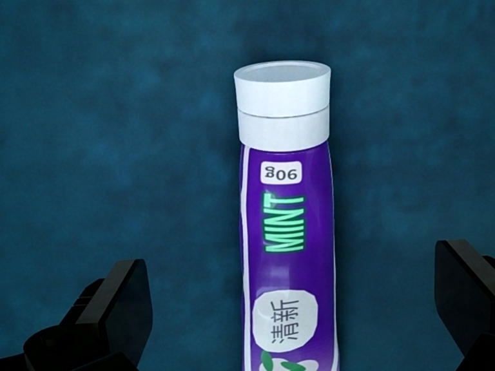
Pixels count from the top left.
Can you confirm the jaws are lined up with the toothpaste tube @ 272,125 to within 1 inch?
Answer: no
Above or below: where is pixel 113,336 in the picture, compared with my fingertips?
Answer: below
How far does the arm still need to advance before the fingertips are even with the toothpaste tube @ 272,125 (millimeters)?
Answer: 34 millimeters
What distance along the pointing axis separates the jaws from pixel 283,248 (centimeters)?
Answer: 4.2 centimeters
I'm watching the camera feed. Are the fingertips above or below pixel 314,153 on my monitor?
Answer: below
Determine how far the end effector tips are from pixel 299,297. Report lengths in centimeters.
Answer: 6.0 centimeters
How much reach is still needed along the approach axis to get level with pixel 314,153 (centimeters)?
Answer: 4.0 centimeters
